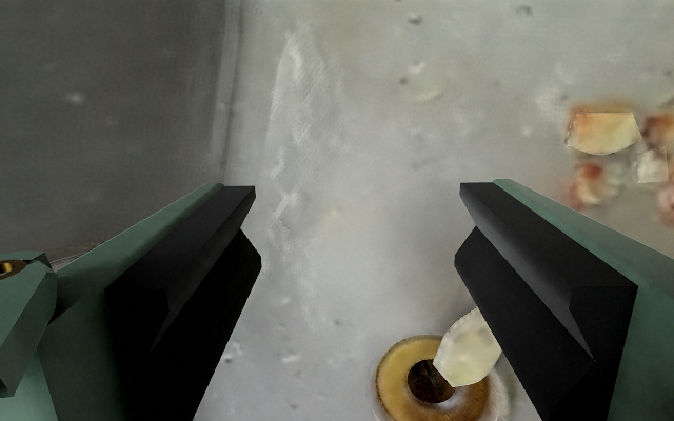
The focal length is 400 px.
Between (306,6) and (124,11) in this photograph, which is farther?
(306,6)

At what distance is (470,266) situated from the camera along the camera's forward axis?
90mm

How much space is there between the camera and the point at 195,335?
6.4cm

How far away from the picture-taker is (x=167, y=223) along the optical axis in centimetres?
6.8

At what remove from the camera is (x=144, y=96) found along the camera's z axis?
0.16 metres

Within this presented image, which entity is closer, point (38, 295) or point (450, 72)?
point (38, 295)

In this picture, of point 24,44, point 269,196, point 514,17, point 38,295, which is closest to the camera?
point 38,295

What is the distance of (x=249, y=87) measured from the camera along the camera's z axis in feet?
0.61

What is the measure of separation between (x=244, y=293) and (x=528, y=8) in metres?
0.16

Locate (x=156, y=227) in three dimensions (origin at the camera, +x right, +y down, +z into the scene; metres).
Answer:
(-0.030, 0.003, 0.066)

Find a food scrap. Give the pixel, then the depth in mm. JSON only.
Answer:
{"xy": [600, 128], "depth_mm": 160}

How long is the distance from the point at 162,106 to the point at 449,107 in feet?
0.40

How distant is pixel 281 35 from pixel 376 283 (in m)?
0.12

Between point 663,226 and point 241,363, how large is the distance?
20.7cm

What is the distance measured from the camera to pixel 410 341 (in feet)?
0.68

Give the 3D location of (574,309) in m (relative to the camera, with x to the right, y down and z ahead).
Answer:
(0.028, 0.012, 0.048)

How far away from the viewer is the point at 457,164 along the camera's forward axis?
179 millimetres

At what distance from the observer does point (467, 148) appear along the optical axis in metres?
0.18
